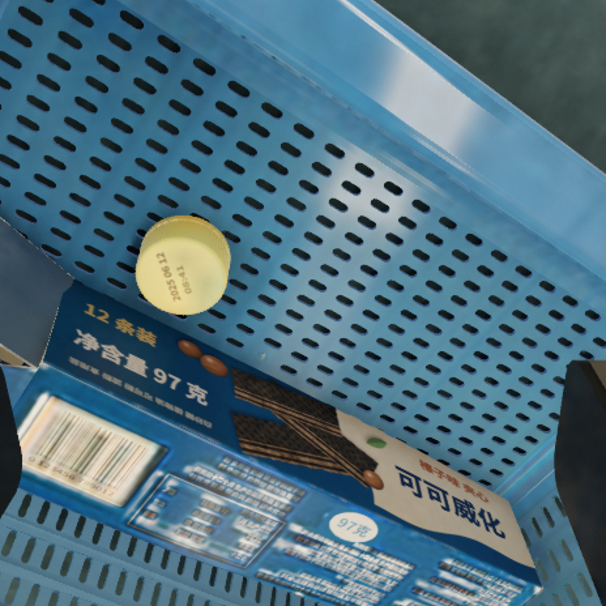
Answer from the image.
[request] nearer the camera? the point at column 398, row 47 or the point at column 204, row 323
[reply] the point at column 398, row 47
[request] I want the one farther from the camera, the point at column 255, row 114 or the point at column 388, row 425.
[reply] the point at column 388, row 425
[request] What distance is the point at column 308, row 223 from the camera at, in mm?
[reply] 264 mm
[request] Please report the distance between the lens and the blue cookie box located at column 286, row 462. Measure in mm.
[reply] 263 mm
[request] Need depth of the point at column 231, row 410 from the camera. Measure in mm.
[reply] 267 mm
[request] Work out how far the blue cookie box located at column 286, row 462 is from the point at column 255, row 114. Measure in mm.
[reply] 117 mm
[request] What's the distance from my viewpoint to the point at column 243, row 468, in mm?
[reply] 255 mm
